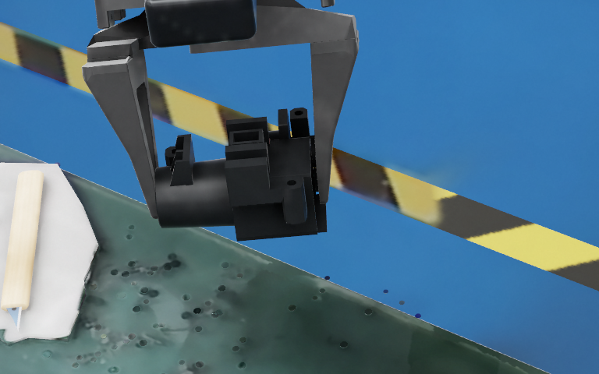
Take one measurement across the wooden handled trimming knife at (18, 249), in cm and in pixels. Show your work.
Actual size ~ 1.5 cm
Endpoints: (7, 248), (35, 251)
Size in the image = sqrt((35 - 7)**2 + (251 - 248)**2) = 28 px
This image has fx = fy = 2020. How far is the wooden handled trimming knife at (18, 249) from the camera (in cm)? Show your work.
Depth = focal length * actual size / size in the image = 2020 * 1.5 / 28 = 108.2 cm
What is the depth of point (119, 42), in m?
0.90
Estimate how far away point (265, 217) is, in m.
0.90
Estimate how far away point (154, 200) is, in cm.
89.5
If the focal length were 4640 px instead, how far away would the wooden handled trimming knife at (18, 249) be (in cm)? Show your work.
Depth = focal length * actual size / size in the image = 4640 * 1.5 / 28 = 248.6 cm
